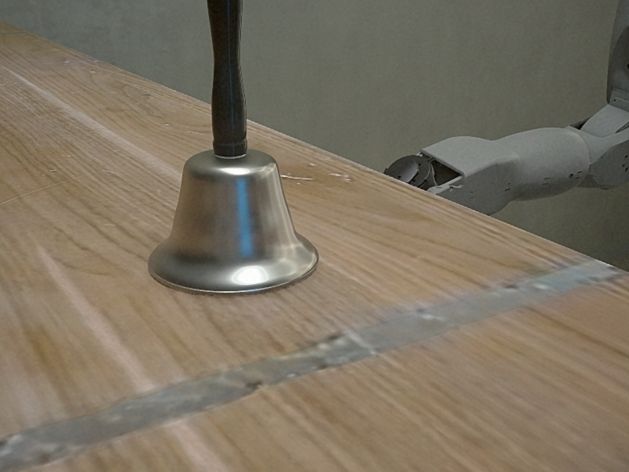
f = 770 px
Let me check the distance from the spot at 557,37 to the handbell at 241,244.
203.1 cm
depth from camera for the spot at 237,48
31.9 cm
Would the handbell at 241,244 be more than 50 cm from the camera in this shot?
no
Tell me: the spot at 81,213 or the spot at 557,37, which is nearer the camera?
the spot at 81,213
Which is nearest the camera out of the spot at 477,336 and the spot at 5,464?
the spot at 5,464
